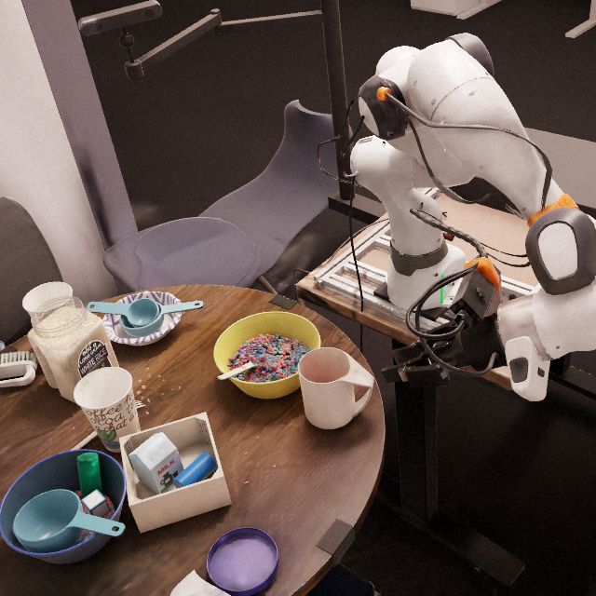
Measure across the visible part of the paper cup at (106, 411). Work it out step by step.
Physical size ≈ 7.5 cm
Endpoints: (90, 422), (133, 394)
Size in pixels = √((133 − 90)² + (422 − 394)²) = 51 px
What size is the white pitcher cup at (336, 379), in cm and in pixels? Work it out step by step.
Physical size ≈ 11.9 cm
Endpoints: (331, 347), (344, 424)
Size in pixels = √((344 − 331)² + (424 − 347)²) = 78 px
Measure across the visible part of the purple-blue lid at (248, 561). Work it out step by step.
Physical size ≈ 9.7 cm
Endpoints: (206, 561), (279, 561)
Size in pixels = 279 − 206 = 73 px
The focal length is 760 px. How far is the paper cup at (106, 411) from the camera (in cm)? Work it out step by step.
Depth = focal length × physical size / size in pixels = 760 × 7.5 / 51 = 111.8 cm
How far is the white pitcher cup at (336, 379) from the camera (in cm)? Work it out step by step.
Depth = focal length × physical size / size in pixels = 760 × 11.9 / 78 = 115.9 cm
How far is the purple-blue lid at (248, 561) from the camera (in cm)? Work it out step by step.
Depth = focal length × physical size / size in pixels = 760 × 9.7 / 73 = 101.0 cm
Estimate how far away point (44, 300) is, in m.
1.376
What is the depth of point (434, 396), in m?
1.857
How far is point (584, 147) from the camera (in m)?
2.035
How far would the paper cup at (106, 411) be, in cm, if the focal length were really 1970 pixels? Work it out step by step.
Depth = focal length × physical size / size in pixels = 1970 × 7.5 / 51 = 289.7 cm
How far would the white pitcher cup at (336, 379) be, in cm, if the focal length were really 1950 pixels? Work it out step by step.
Depth = focal length × physical size / size in pixels = 1950 × 11.9 / 78 = 297.5 cm
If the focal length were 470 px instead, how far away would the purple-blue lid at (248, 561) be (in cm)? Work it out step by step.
Depth = focal length × physical size / size in pixels = 470 × 9.7 / 73 = 62.5 cm
